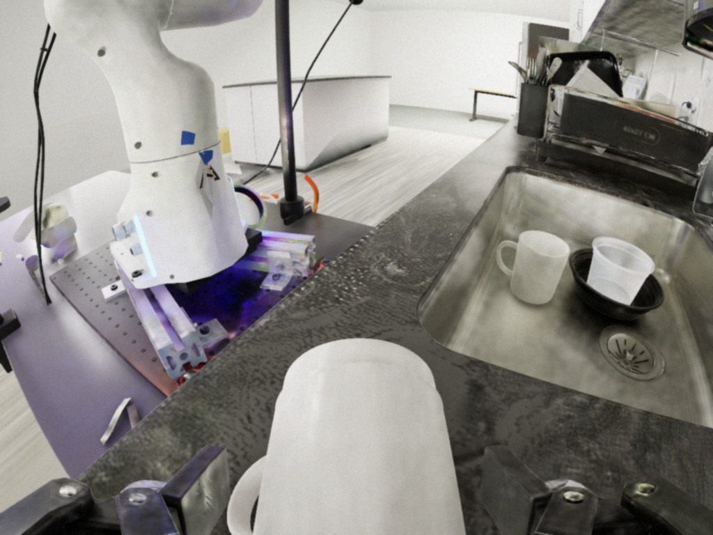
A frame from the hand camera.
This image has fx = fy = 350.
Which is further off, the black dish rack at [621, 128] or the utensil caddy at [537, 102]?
It's the utensil caddy.
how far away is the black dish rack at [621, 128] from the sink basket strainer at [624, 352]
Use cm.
Around 43.0 cm, point to point.
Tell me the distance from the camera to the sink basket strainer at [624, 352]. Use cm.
Its depth is about 41.7 cm.
